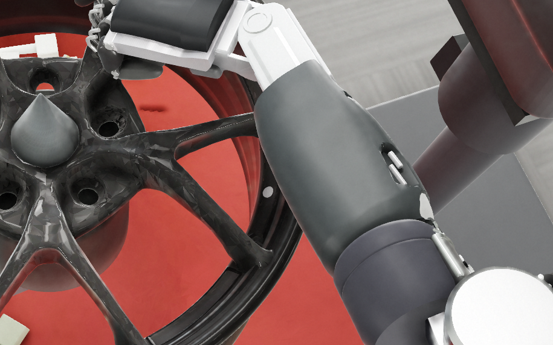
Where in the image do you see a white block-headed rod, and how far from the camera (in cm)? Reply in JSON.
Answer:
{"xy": [9, 333], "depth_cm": 122.9}

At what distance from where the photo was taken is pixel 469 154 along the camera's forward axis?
44.79 inches

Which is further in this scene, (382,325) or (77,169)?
(77,169)

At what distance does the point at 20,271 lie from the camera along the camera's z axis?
0.581m

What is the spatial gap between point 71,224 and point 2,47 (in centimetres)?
111.7

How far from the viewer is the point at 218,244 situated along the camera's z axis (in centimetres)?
139.4

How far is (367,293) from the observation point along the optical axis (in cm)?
41.9

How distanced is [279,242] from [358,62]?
1.311m

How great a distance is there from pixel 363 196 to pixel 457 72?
0.475m

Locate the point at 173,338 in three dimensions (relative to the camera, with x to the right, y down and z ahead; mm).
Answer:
(-79, 128, 618)

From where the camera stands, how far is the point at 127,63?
0.609m

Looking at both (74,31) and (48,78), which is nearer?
(48,78)

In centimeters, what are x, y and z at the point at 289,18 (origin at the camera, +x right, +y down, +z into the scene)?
(0.9, -10.8, 55.1)

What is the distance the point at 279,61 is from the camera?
528 millimetres

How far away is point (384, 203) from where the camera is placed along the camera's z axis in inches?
17.52

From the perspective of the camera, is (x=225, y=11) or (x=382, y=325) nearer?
(x=382, y=325)

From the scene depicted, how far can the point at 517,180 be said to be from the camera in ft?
5.962

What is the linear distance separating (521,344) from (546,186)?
157.8 cm
